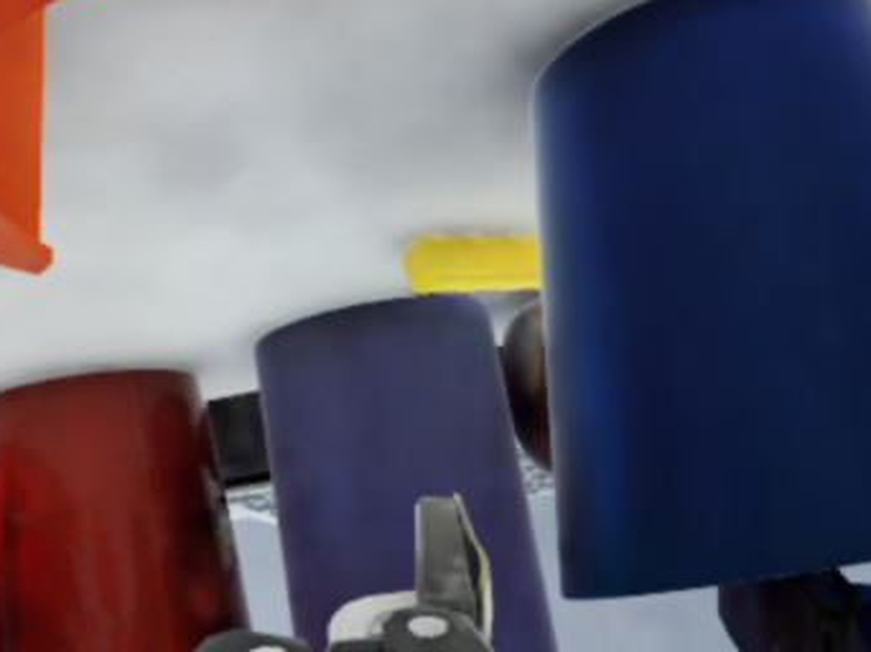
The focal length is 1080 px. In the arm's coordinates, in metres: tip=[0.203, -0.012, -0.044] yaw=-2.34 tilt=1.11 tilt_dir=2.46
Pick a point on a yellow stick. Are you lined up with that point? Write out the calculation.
Yellow stick: pixel (457, 271)
Spot straight below the gripper: (574, 494)
Error right in the image ≈ -0.004 m
Error up in the image ≈ -0.061 m (as if seen from straight overhead; perspective puts the point's pixel above the landing spot)
Image right, in the arm's axes = (cos(yaw), sin(yaw)) = (cos(-2.34), sin(-2.34)) = (-0.696, -0.718)
Image up, in the arm's axes = (-sin(yaw), cos(yaw)) = (0.718, -0.696)
Move = error right * image right + error up * image up = -0.004 * (-0.696, -0.718) + (-0.061) * (0.718, -0.696) = (-0.041, 0.045) m
Goal = tip + move = (0.203, -0.012) + (-0.041, 0.045) = (0.162, 0.033) m
Distance to move = sqrt((-0.041)^2 + 0.045^2) = 0.061 m
Lined up (within 0.02 m)? 0.061 >= 0.02, so no
